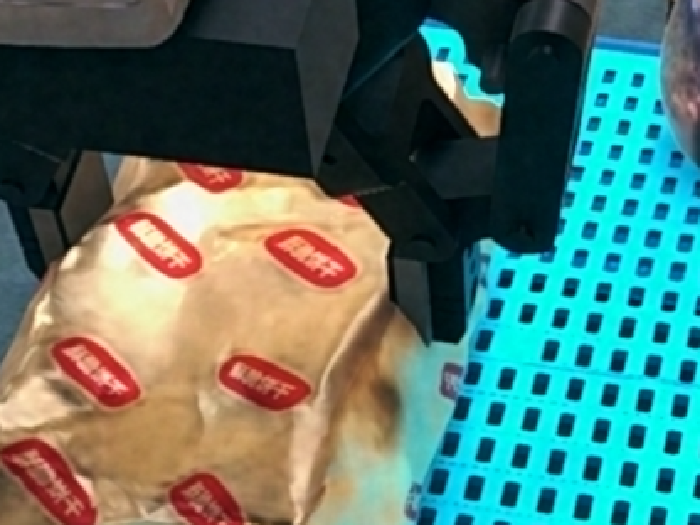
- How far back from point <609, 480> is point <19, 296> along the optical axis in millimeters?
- The gap is 224 millimeters.
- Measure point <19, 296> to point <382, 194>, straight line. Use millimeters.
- Estimated: 315 millimeters.
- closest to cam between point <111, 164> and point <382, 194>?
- Should be point <382, 194>.
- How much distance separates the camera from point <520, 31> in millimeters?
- Its depth is about 354 millimeters.
